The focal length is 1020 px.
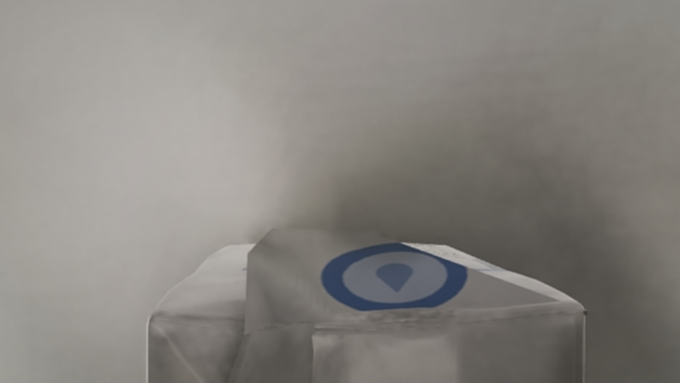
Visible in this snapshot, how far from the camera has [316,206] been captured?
20.4cm

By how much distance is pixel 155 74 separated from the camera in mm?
202

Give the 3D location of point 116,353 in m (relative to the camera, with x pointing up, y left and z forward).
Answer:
(-0.033, 0.045, 0.204)

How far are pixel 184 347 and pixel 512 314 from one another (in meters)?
0.027

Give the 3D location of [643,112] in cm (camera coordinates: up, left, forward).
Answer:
(1.6, -6.1, 20.4)

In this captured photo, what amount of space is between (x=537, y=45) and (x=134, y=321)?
0.321 feet

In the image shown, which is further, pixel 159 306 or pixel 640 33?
pixel 640 33

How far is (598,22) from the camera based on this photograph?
0.203 meters

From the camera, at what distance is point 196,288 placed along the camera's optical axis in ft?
0.332

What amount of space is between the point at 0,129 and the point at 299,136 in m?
0.059

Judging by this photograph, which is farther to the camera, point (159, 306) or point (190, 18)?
point (190, 18)

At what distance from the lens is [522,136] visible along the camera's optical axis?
0.203 metres

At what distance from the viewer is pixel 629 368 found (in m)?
0.205

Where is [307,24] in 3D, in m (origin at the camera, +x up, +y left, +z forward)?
(0.033, 0.007, 0.202)

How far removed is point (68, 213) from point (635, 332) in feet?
0.382

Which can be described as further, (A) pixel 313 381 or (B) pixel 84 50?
(B) pixel 84 50

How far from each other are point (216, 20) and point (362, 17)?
0.029 metres

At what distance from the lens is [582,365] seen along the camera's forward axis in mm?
83

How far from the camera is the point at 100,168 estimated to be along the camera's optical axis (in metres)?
0.203

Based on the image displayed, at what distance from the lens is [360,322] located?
3.30 inches
